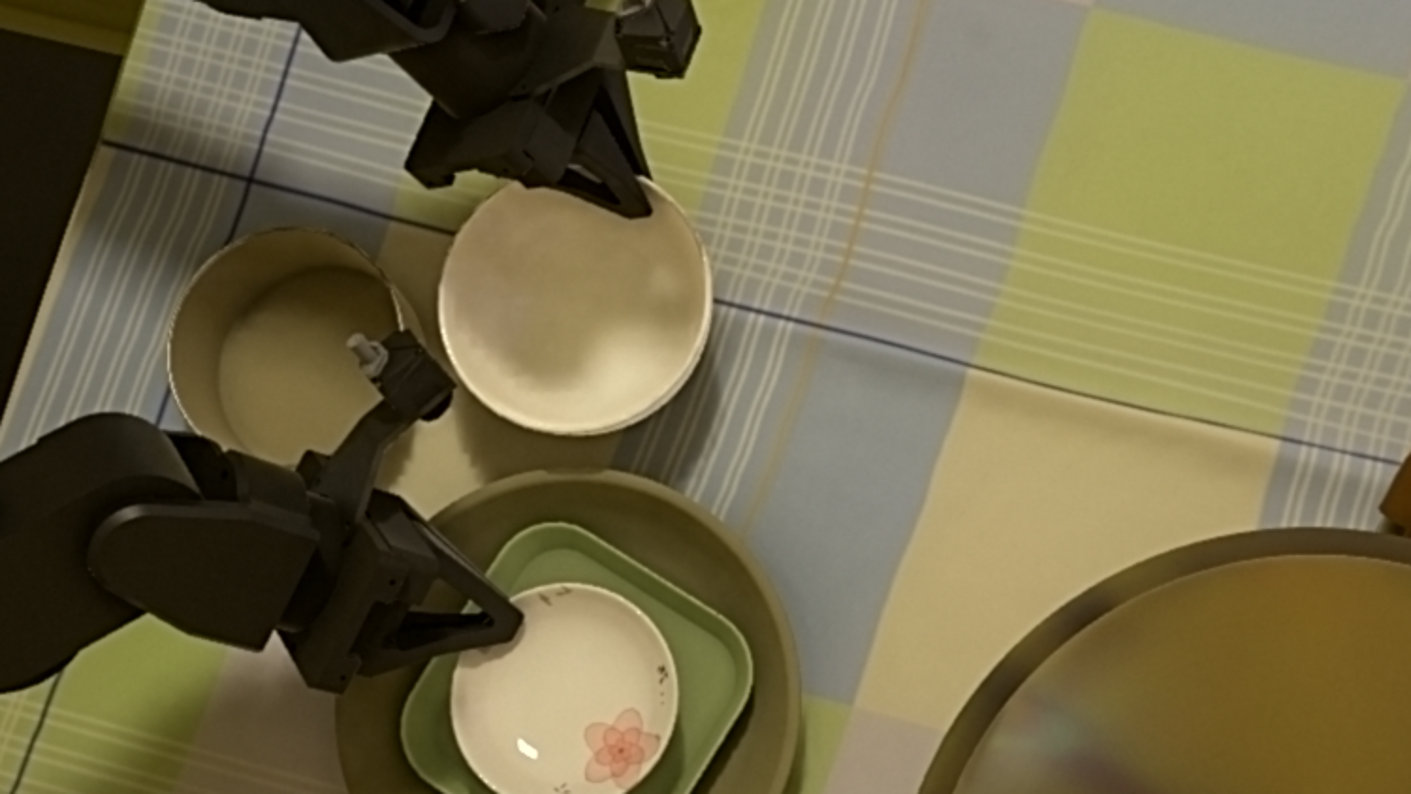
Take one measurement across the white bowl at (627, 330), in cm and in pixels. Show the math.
Real span ≈ 12.1 cm
Endpoints: (438, 312), (712, 300)
Span in pixels = √((712 - 438)² + (312 - 300)²) = 274 px
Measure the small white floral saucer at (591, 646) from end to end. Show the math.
Real span ≈ 10.0 cm
Endpoints: (487, 784), (645, 615)
Span in pixels = √((645 - 487)² + (784 - 615)²) = 231 px
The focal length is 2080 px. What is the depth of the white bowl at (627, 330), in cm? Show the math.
Depth = focal length × real span / span in pixels = 2080 × 12.1 / 274 = 91.9 cm
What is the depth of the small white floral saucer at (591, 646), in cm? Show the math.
Depth = focal length × real span / span in pixels = 2080 × 10.0 / 231 = 90.0 cm
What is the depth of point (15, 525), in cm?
75.8
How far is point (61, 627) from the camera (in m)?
0.782
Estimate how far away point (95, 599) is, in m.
0.783
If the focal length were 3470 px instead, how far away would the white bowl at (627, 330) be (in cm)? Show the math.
Depth = focal length × real span / span in pixels = 3470 × 12.1 / 274 = 153.2 cm
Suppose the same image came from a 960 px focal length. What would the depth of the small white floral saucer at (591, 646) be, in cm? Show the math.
Depth = focal length × real span / span in pixels = 960 × 10.0 / 231 = 41.6 cm
